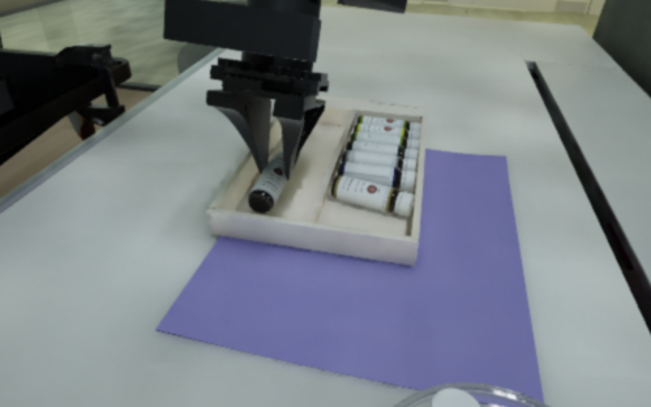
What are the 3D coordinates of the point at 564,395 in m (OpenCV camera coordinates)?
(0.151, 0.122, 0.285)

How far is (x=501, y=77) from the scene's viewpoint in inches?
30.49

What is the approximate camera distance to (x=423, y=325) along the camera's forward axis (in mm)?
326

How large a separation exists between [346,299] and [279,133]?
273mm

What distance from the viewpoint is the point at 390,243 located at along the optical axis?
0.363 m

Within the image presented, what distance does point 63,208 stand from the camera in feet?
1.430

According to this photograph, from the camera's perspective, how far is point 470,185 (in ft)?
1.582

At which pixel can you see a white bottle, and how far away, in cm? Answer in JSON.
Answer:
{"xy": [260, 195], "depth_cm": 38.6}

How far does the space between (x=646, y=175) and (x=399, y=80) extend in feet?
1.246

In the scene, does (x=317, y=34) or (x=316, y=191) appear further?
(x=316, y=191)

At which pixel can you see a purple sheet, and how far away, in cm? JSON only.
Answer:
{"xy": [437, 311], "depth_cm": 33.7}

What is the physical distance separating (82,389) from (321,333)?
154mm

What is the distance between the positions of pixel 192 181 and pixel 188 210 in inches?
2.06

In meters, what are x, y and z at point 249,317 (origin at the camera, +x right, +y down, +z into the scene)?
(-0.055, 0.083, 0.328)

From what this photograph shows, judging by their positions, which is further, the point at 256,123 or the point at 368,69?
the point at 368,69

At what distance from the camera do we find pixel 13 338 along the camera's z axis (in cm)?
31.1

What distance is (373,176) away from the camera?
1.489 feet

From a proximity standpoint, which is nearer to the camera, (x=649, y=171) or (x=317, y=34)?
(x=317, y=34)

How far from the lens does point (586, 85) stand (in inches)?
29.61
